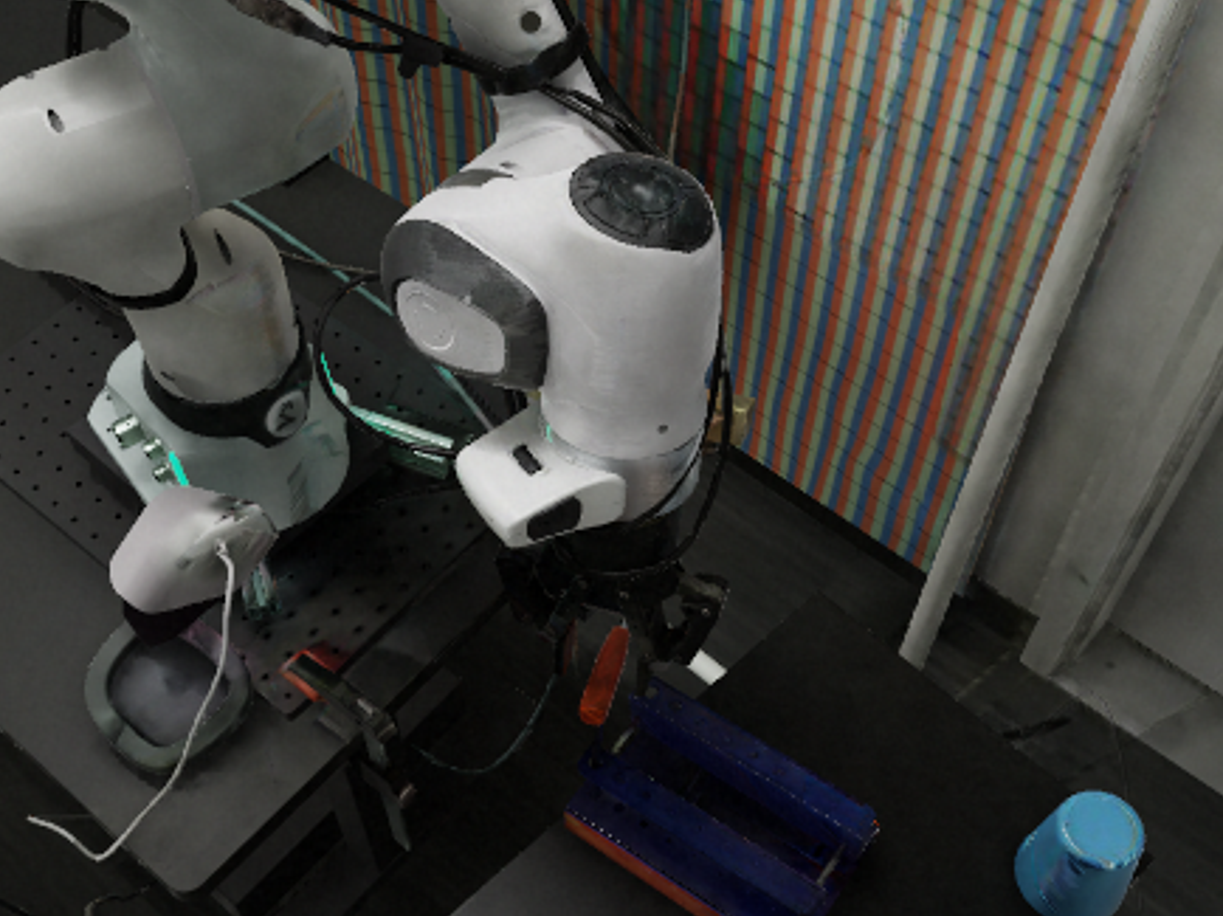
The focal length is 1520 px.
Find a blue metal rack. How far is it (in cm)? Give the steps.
Position in the image: (731, 858)
Opposite edges: (665, 894), (766, 742)
Span in the image = √((766 - 665)² + (894 - 742)²) = 182 px
True span ≈ 12.9 cm
Distance from the camera = focal length · true span / span in the image = 1520 · 12.9 / 182 = 107.7 cm
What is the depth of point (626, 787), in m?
1.035
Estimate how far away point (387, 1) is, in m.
2.277
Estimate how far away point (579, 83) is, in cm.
80.0
